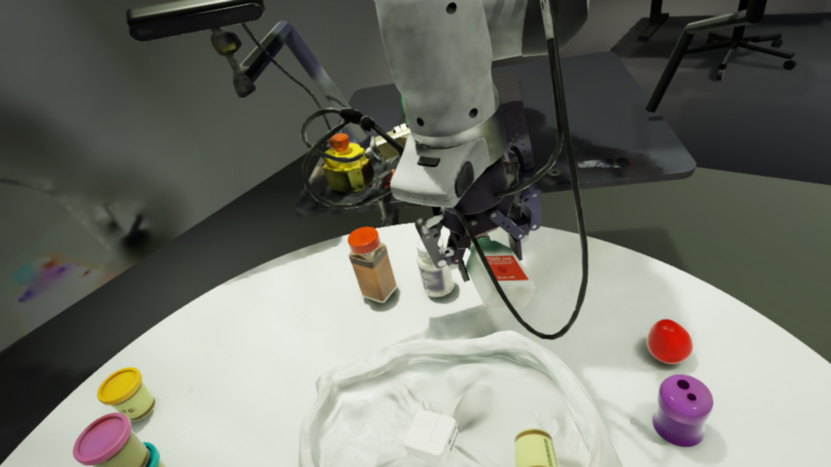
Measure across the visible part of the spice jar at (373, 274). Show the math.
Real span ≈ 5.5 cm
Edge pixels: (356, 279), (392, 269)
Span in pixels = √((392 - 356)² + (279 - 269)²) = 37 px
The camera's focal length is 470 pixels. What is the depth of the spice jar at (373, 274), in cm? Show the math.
Depth = focal length · real span / span in pixels = 470 · 5.5 / 37 = 69.9 cm
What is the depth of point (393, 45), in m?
0.363
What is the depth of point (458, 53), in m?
0.357
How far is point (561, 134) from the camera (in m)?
0.376
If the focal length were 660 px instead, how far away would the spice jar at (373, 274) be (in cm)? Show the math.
Depth = focal length · real span / span in pixels = 660 · 5.5 / 37 = 98.1 cm
